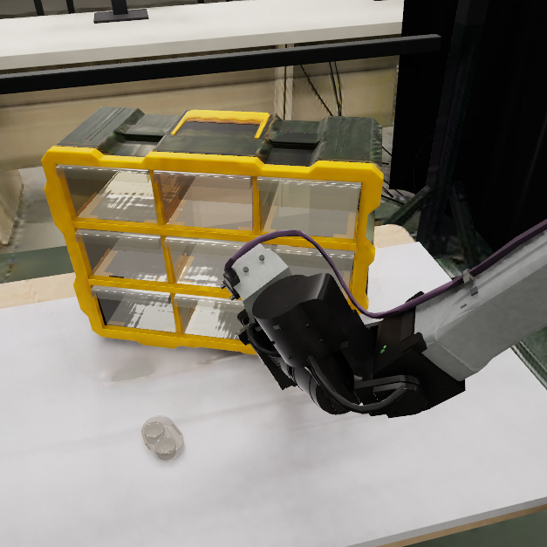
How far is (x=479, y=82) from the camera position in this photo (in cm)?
178.9

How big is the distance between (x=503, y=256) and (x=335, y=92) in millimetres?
1876

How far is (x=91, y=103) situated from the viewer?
1.972 meters

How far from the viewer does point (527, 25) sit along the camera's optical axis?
1573mm

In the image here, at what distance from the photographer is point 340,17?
210.6 centimetres

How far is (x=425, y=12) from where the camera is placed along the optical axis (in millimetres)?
1661

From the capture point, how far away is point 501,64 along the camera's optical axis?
171.5 cm

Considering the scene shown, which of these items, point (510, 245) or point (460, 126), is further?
point (460, 126)

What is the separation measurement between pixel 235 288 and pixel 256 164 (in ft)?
0.490

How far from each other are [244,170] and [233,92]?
1609 mm

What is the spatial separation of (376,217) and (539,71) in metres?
0.895

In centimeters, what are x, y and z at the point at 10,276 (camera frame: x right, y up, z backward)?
(-101.2, -1.0, -201.1)

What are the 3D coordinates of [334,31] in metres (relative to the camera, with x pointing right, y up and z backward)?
(0.227, 0.898, -1.983)

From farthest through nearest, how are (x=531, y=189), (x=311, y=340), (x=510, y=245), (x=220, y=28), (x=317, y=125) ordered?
(x=220, y=28), (x=531, y=189), (x=317, y=125), (x=311, y=340), (x=510, y=245)

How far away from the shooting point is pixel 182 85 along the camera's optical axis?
2.017 m

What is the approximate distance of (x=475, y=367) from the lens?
16.11 inches

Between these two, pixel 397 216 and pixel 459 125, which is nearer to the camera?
pixel 459 125

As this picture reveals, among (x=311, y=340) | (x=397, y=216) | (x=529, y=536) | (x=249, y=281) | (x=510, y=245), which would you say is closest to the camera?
(x=510, y=245)

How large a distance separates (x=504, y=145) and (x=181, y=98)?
117.3cm

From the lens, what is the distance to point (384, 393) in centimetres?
42.2

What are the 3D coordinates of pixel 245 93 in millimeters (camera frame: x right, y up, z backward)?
(-110, 709, -2094)

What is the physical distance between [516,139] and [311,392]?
4.942 feet

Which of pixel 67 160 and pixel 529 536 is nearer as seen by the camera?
pixel 67 160
